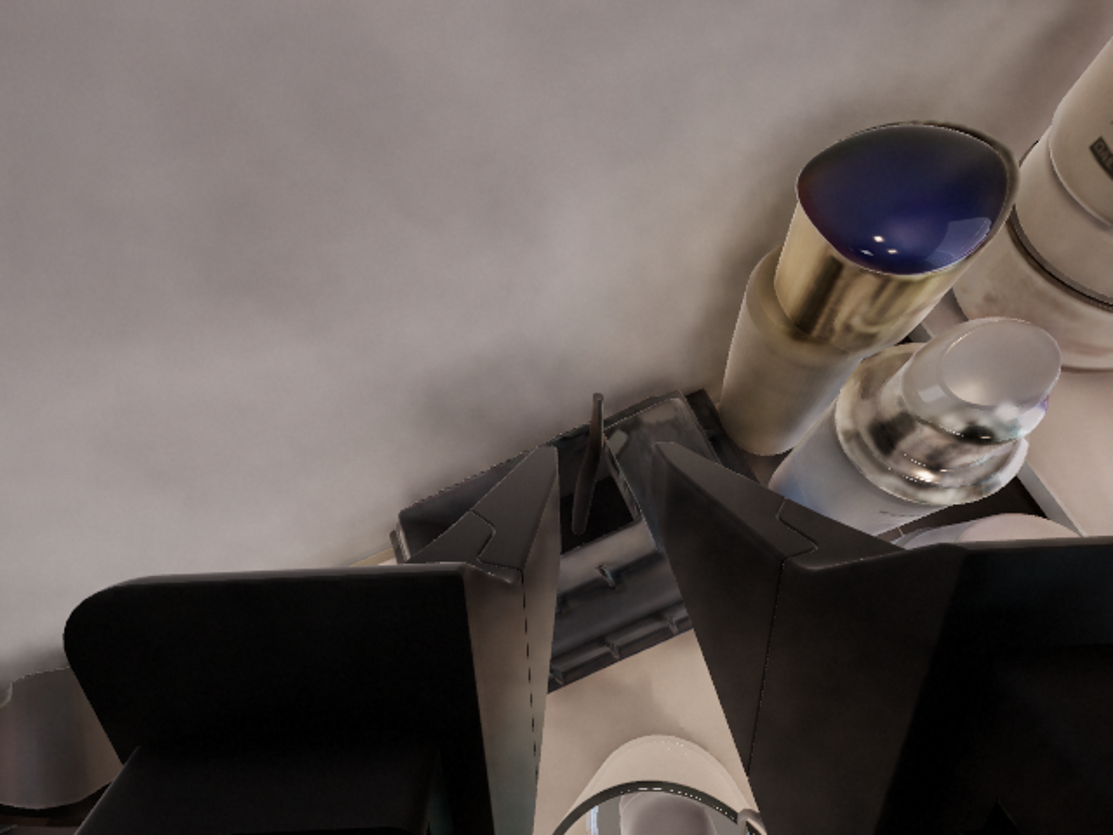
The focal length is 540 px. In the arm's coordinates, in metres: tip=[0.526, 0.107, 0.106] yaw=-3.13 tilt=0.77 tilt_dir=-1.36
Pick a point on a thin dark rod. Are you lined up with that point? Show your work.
Thin dark rod: pixel (586, 470)
Going straight down, the gripper lands at: (634, 534)
Gap right in the picture ≈ -0.009 m
Gap up in the picture ≈ 0.011 m
Picture right, in the arm's axes = (cos(yaw), sin(yaw)) = (cos(-3.13), sin(-3.13)) = (-1.000, -0.012)
Picture up, in the arm's axes = (-sin(yaw), cos(yaw)) = (0.012, -1.000)
Move = gap right × picture right + gap up × picture up = -0.009 × (-1.000, -0.012) + 0.011 × (0.012, -1.000) = (0.009, -0.011) m
Target = tip + move = (0.526, 0.107) + (0.009, -0.011) = (0.535, 0.096) m
Distance to move = √(0.009² + (-0.011)²) = 0.014 m
Lined up (within 0.02 m)? 0.014 < 0.02, so yes
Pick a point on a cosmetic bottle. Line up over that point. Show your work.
Cosmetic bottle: pixel (899, 414)
Going straight down, the gripper lands at: (634, 534)
Gap right in the picture ≈ 0.070 m
Gap up in the picture ≈ 0.015 m
Picture right, in the arm's axes = (cos(yaw), sin(yaw)) = (cos(-3.13), sin(-3.13)) = (-1.000, -0.012)
Picture up, in the arm's axes = (-sin(yaw), cos(yaw)) = (0.012, -1.000)
Move = gap right × picture right + gap up × picture up = 0.070 × (-1.000, -0.012) + 0.015 × (0.012, -1.000) = (-0.070, -0.016) m
Target = tip + move = (0.526, 0.107) + (-0.070, -0.016) = (0.456, 0.091) m
Distance to move = √((-0.070)² + (-0.016)²) = 0.072 m
Lined up before moving (within 0.02 m)? 0.072 ≥ 0.02, so no
